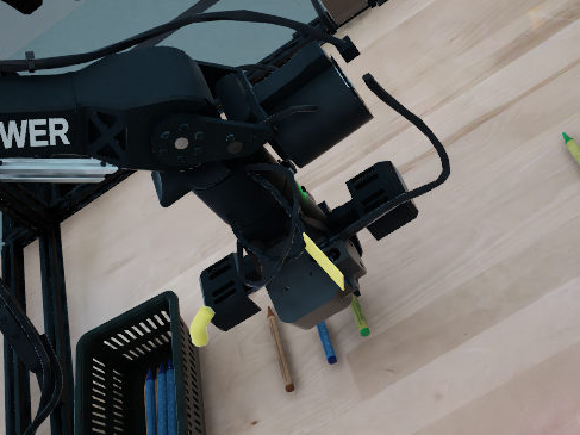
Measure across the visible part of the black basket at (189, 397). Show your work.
Physical size ≈ 11.3 cm
Edge pixels: (75, 383), (200, 383)
Size in pixels = 200 - 75 = 125 px
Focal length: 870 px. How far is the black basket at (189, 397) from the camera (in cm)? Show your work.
Depth = focal length · physical size / size in pixels = 870 · 11.3 / 125 = 78.6 cm
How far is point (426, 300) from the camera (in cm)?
70.8
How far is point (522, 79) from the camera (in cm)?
78.3
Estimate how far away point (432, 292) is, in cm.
70.9
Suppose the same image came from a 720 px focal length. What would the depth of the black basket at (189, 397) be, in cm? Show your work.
Depth = focal length · physical size / size in pixels = 720 · 11.3 / 125 = 65.1 cm
